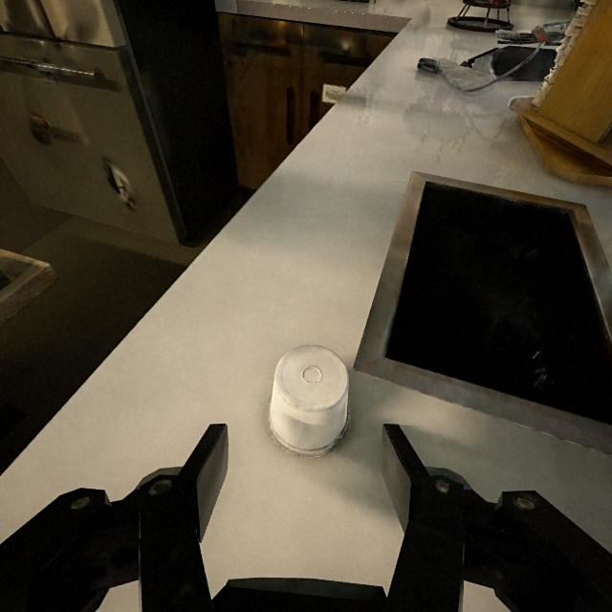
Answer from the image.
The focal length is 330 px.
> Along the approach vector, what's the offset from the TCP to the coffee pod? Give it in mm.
15
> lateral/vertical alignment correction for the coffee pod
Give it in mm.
right: 3 and up: 16
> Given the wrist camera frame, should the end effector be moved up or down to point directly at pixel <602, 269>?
up
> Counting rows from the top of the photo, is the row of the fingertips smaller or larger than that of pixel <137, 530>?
smaller
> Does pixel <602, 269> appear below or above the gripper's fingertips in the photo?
above
